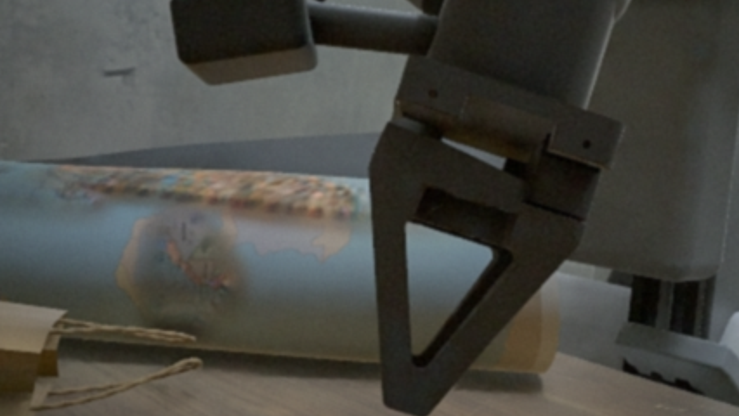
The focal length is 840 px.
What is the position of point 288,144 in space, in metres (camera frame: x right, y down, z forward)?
(-0.068, -0.054, 0.722)

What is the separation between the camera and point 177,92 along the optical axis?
4.819ft

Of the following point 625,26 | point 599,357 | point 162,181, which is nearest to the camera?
point 162,181

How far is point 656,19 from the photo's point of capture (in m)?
0.810

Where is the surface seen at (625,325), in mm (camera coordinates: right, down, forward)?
(286, 131, 926)

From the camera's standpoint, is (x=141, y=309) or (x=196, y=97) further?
(x=196, y=97)

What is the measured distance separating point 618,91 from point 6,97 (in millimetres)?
924

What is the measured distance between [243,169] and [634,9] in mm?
417

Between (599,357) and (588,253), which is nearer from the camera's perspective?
(588,253)

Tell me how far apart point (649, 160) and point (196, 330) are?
46.9cm

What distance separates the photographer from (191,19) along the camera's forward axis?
0.265 m

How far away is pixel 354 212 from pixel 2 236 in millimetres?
242

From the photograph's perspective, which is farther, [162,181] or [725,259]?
[725,259]

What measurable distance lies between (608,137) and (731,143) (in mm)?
656

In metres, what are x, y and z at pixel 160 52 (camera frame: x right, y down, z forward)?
(-0.351, -0.261, 1.443)

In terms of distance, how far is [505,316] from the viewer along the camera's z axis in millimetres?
255

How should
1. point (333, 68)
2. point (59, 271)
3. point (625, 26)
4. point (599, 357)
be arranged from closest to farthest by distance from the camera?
point (59, 271) → point (625, 26) → point (599, 357) → point (333, 68)

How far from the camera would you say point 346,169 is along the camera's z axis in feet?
2.358

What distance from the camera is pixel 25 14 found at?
4.294ft

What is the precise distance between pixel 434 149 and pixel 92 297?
1.354ft

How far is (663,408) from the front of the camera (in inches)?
22.74

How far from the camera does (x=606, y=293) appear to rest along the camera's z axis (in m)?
1.052

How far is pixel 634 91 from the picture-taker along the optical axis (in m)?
0.829
